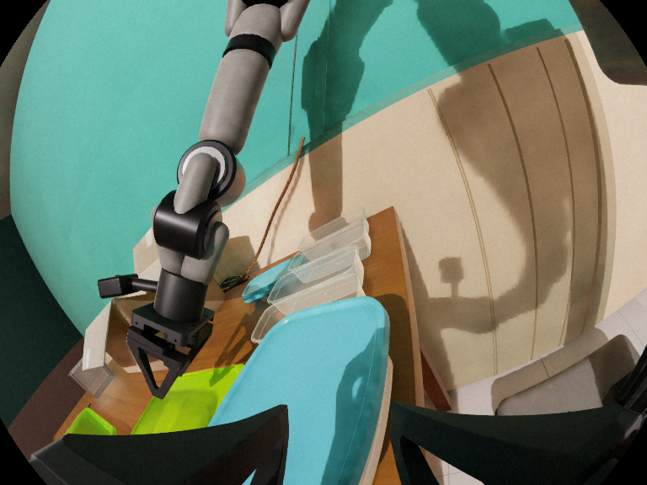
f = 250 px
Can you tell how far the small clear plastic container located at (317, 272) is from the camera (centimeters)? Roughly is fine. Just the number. 38
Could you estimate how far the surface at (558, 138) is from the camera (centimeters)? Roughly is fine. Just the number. 35
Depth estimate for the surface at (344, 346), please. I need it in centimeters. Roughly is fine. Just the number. 15
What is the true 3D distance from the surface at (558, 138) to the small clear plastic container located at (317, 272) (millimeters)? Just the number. 581
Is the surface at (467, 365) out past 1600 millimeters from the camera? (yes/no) no
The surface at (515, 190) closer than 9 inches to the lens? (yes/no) no
